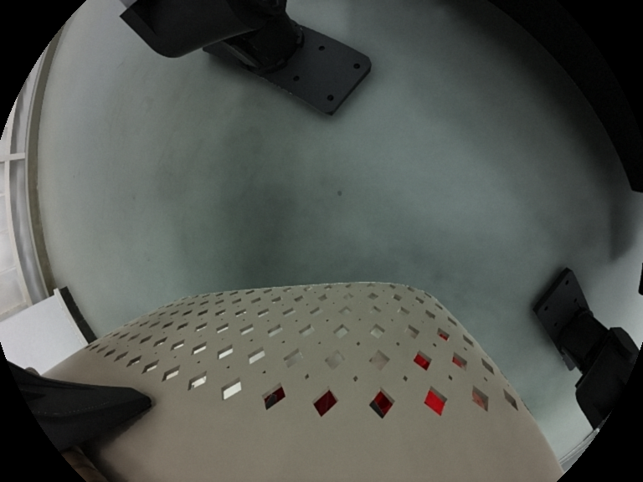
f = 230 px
Checking: how far is pixel (573, 310) from my camera right now? Say it as you would aloud.
six inches

What's the distance to pixel (147, 208) from the camera position? Say it as you would aloud.
eleven inches

what depth is pixel (509, 212) at
Say it as you would aloud.
seven inches

So how far away from us is pixel (364, 166) in this picture? Say it as you would aloud.
eight inches

Which is farther from the spot the photo was taken from, pixel (162, 411) or pixel (552, 153)?
pixel (552, 153)

How far does pixel (509, 212) sit from pixel (394, 345)? Say it as you would aloud.
eight inches

